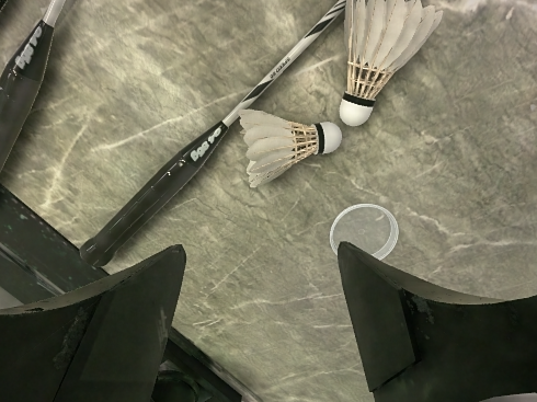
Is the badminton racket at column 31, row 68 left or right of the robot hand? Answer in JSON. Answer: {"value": "left"}
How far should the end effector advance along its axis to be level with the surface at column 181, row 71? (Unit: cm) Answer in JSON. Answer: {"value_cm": 17.3}
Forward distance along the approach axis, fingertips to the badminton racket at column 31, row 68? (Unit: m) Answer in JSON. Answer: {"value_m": 0.163}
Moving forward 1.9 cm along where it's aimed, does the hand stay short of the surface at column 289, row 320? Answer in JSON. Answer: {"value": true}
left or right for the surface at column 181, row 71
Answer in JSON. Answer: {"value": "left"}
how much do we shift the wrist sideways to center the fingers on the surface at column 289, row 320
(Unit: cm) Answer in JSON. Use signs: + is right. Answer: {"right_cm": 3.0}
